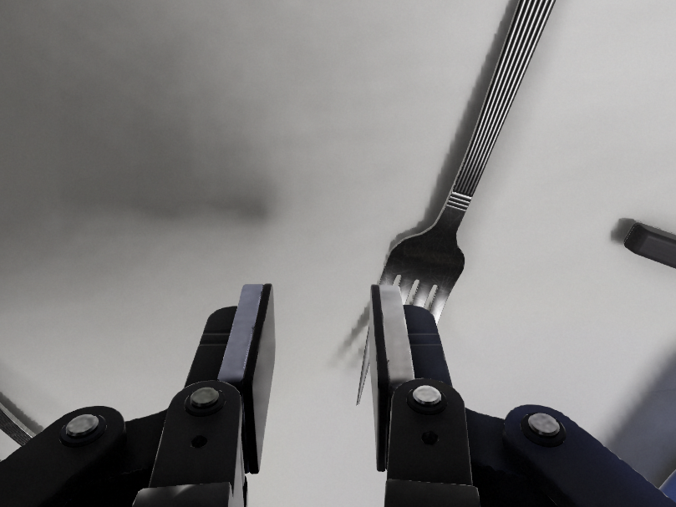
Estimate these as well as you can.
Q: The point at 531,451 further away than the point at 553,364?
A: no
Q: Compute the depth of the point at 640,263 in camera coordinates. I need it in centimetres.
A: about 21.6 cm
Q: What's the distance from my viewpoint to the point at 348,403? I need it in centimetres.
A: about 24.5 cm
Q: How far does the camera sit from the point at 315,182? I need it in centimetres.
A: about 20.4 cm
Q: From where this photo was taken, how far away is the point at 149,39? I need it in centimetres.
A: about 18.3 cm
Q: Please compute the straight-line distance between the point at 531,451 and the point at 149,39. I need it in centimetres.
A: about 15.6 cm
